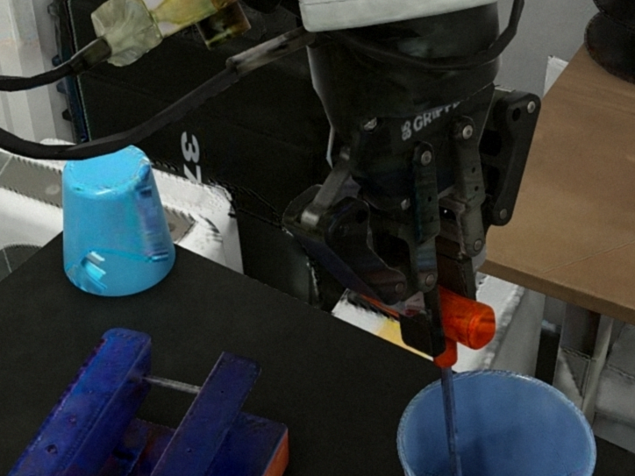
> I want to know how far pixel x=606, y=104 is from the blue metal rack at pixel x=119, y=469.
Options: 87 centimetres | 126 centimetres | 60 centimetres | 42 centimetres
87 centimetres
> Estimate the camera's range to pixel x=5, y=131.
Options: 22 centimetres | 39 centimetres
39 centimetres
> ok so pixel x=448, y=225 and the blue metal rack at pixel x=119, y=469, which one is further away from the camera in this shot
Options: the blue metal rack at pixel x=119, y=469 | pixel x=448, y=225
the blue metal rack at pixel x=119, y=469
